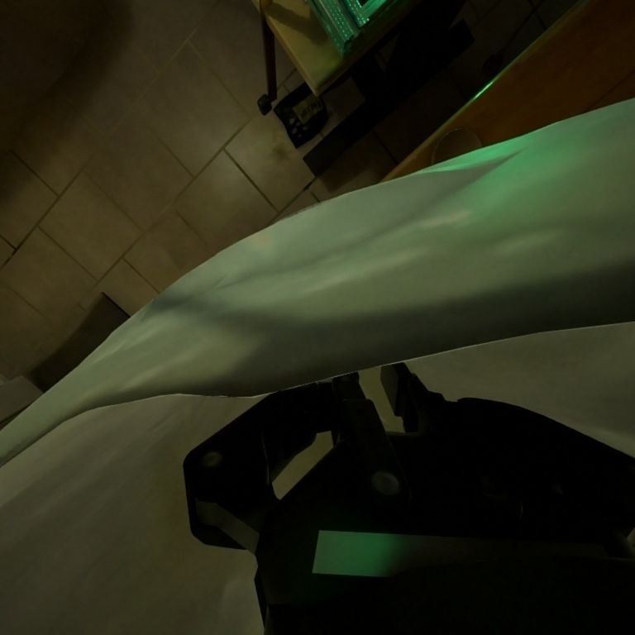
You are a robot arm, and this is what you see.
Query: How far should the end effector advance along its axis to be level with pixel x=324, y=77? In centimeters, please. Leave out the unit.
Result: 32.0
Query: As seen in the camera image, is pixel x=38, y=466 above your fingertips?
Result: no
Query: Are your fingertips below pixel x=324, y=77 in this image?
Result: yes
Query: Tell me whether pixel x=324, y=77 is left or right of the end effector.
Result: left
